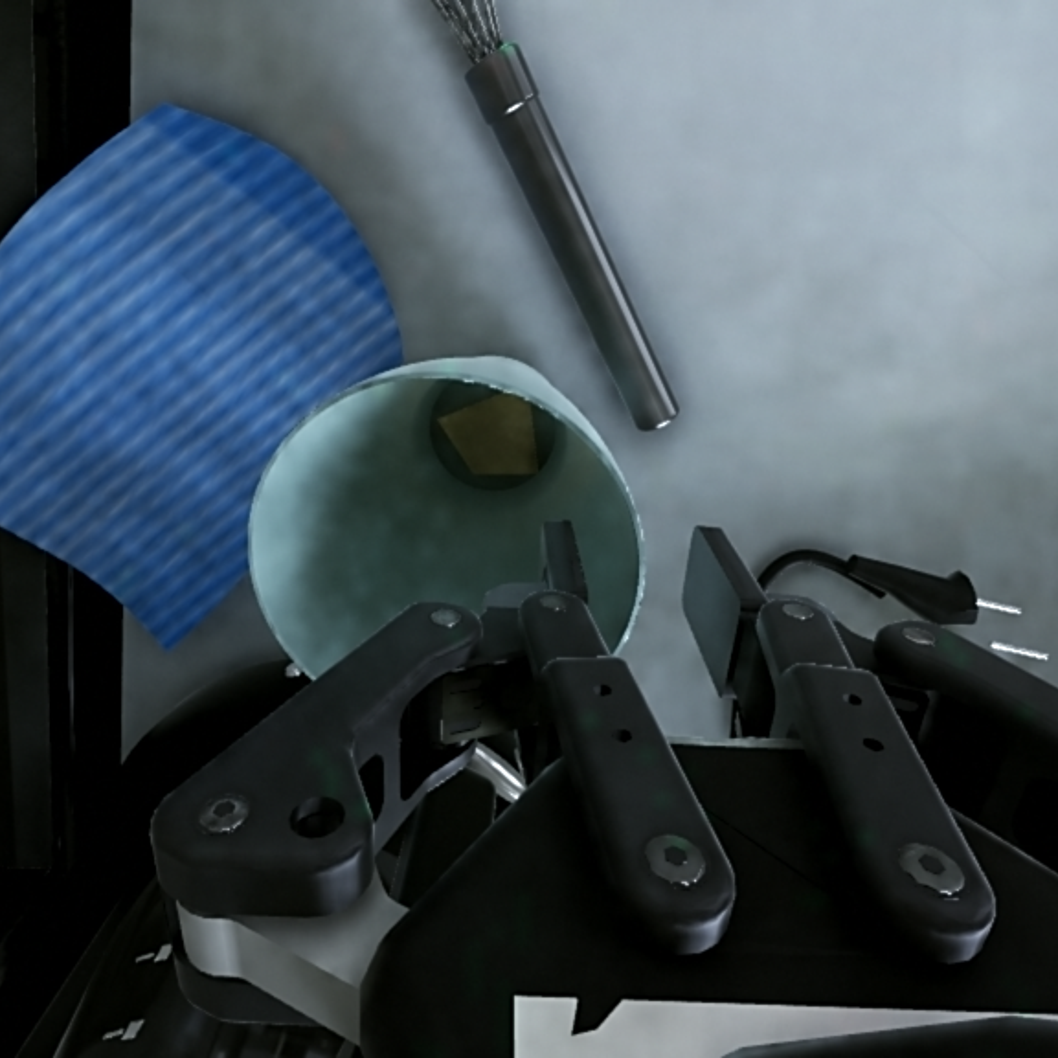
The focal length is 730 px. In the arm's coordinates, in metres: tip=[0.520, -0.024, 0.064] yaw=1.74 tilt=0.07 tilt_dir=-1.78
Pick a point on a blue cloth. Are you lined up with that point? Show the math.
Blue cloth: pixel (89, 300)
Going straight down, the gripper lands at: (625, 550)
Error right in the image ≈ -0.173 m
Error up in the image ≈ 0.042 m
Image right, in the arm's axes = (cos(yaw), sin(yaw)) = (cos(1.74), sin(1.74)) = (-0.168, 0.986)
Image up, in the arm's axes = (-sin(yaw), cos(yaw)) = (-0.986, -0.168)
Move = error right · image right + error up · image up = -0.173 · (-0.168, 0.986) + 0.042 · (-0.986, -0.168) = (-0.012, -0.178) m
New position = tip + move = (0.520, -0.024) + (-0.012, -0.178) = (0.508, -0.202) m
Distance to move = √((-0.012)² + (-0.178)²) = 0.178 m
Lined up (within 0.02 m)? 0.178 ≥ 0.02, so no
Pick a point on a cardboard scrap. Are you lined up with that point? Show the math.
Cardboard scrap: pixel (507, 425)
Going straight down, the gripper lands at: (625, 550)
Error right in the image ≈ -0.036 m
Error up in the image ≈ 0.003 m
Image right, in the arm's axes = (cos(yaw), sin(yaw)) = (cos(1.74), sin(1.74)) = (-0.168, 0.986)
Image up, in the arm's axes = (-sin(yaw), cos(yaw)) = (-0.986, -0.168)
Move = error right · image right + error up · image up = -0.036 · (-0.168, 0.986) + 0.003 · (-0.986, -0.168) = (0.003, -0.036) m
New position = tip + move = (0.520, -0.024) + (0.003, -0.036) = (0.523, -0.060) m
Distance to move = √(0.003² + (-0.036)²) = 0.036 m
Lined up (within 0.02 m)? 0.036 ≥ 0.02, so no
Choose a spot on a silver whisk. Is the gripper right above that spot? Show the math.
Silver whisk: pixel (526, 133)
Going straight down, the gripper lands at: (625, 550)
Error right in the image ≈ -0.034 m
Error up in the image ≈ 0.097 m
Image right, in the arm's axes = (cos(yaw), sin(yaw)) = (cos(1.74), sin(1.74)) = (-0.168, 0.986)
Image up, in the arm's axes = (-sin(yaw), cos(yaw)) = (-0.986, -0.168)
Move = error right · image right + error up · image up = -0.034 · (-0.168, 0.986) + 0.097 · (-0.986, -0.168) = (-0.090, -0.050) m
New position = tip + move = (0.520, -0.024) + (-0.090, -0.050) = (0.430, -0.074) m
Distance to move = √((-0.090)² + (-0.050)²) = 0.103 m
Lined up (within 0.02 m)? 0.103 ≥ 0.02, so no
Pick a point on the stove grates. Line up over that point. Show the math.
Stove grates: pixel (17, 667)
Going straight down, the gripper lands at: (625, 550)
Error right in the image ≈ -0.231 m
Error up in the image ≈ -0.107 m
Image right, in the arm's axes = (cos(yaw), sin(yaw)) = (cos(1.74), sin(1.74)) = (-0.168, 0.986)
Image up, in the arm's axes = (-sin(yaw), cos(yaw)) = (-0.986, -0.168)
Move = error right · image right + error up · image up = -0.231 · (-0.168, 0.986) + (-0.107) · (-0.986, -0.168) = (0.144, -0.210) m
New position = tip + move = (0.520, -0.024) + (0.144, -0.210) = (0.664, -0.234) m
Distance to move = √(0.144² + (-0.210)²) = 0.255 m
Lined up already (within 0.02 m)? 0.255 ≥ 0.02, so no
